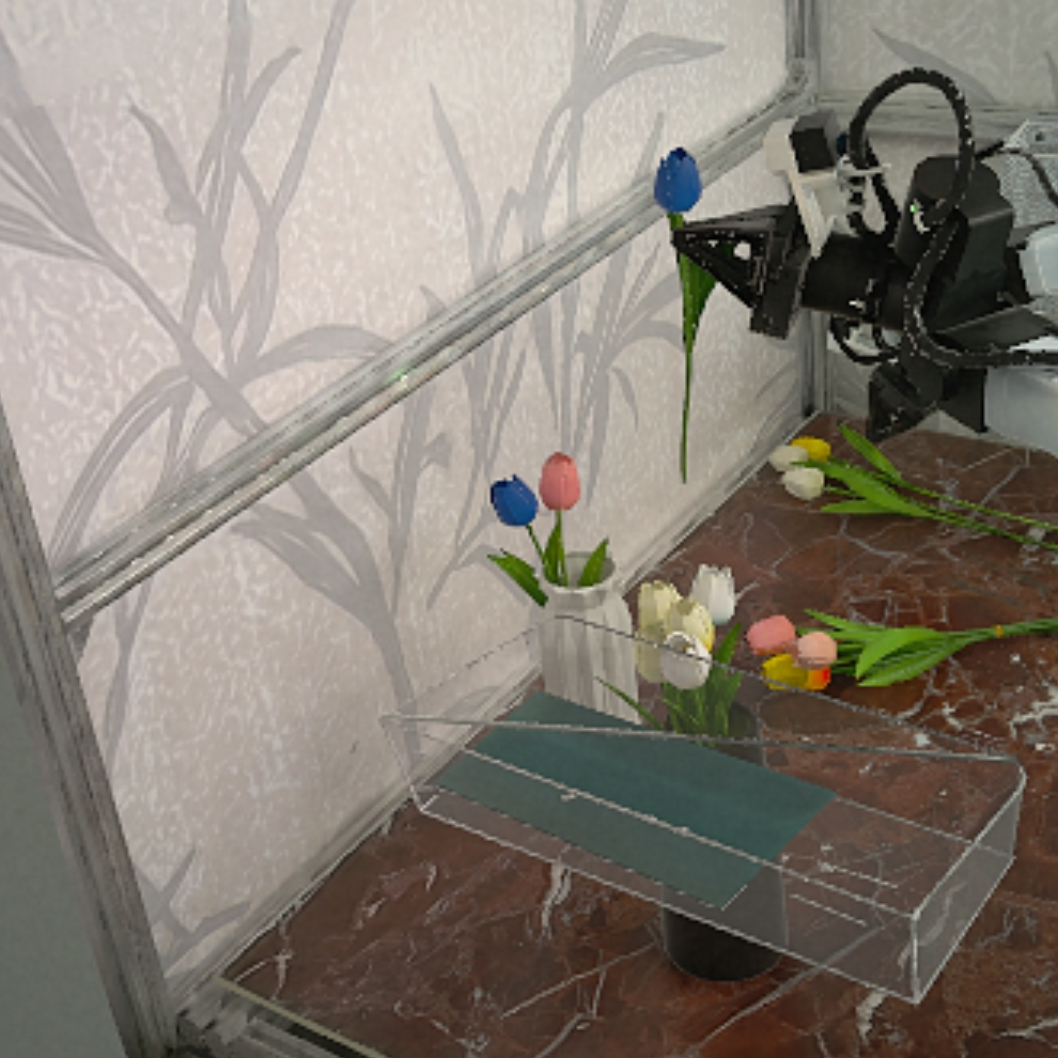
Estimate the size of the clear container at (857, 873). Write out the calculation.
Physical size ≈ 34.1 cm
Edge pixels: (445, 678), (991, 891)
Size in the image = √((991 - 445)² + (891 - 678)²) = 586 px
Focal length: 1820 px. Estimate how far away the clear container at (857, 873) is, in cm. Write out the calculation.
Depth = focal length × physical size / size in the image = 1820 × 34.1 / 586 = 105.9 cm
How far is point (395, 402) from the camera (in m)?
1.526
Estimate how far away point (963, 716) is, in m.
1.642
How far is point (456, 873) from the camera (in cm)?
155.9
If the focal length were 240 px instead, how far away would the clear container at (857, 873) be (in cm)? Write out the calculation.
Depth = focal length × physical size / size in the image = 240 × 34.1 / 586 = 14.0 cm
